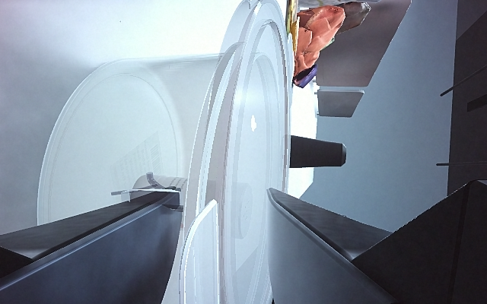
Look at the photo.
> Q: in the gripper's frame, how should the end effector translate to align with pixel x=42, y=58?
72 millimeters to the left / 43 millimeters up.
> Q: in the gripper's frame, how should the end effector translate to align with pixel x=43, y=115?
73 millimeters to the left / 21 millimeters up.
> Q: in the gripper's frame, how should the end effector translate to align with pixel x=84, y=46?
66 millimeters to the left / 49 millimeters up.
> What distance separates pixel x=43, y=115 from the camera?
139 millimeters.
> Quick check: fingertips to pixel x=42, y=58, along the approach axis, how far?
49 millimeters.
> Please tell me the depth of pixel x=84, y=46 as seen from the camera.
159 millimeters.
